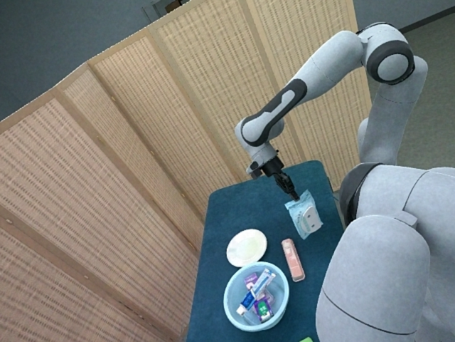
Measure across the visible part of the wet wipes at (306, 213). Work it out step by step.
Real size ~ 9.8 cm
Edge pixels: (292, 220), (316, 209)
Apparent size = sqrt((316 - 292)**2 + (220 - 209)**2) = 26 px
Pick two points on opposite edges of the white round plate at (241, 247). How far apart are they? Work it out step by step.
Real size ~ 20.0 cm
Edge pixels: (226, 254), (266, 240)
Apparent size = sqrt((266 - 226)**2 + (254 - 240)**2) = 42 px
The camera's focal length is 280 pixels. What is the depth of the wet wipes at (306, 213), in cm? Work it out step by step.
Depth = focal length * real size / apparent size = 280 * 9.8 / 26 = 105.5 cm
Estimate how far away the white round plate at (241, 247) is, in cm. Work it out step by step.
Depth = focal length * real size / apparent size = 280 * 20.0 / 42 = 133.3 cm
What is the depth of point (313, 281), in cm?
106.6
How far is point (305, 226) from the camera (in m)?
1.017
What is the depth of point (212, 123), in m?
1.851
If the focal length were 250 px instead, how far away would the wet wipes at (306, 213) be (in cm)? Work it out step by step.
Depth = focal length * real size / apparent size = 250 * 9.8 / 26 = 94.2 cm
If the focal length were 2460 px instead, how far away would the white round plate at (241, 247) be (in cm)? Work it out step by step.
Depth = focal length * real size / apparent size = 2460 * 20.0 / 42 = 1171.4 cm
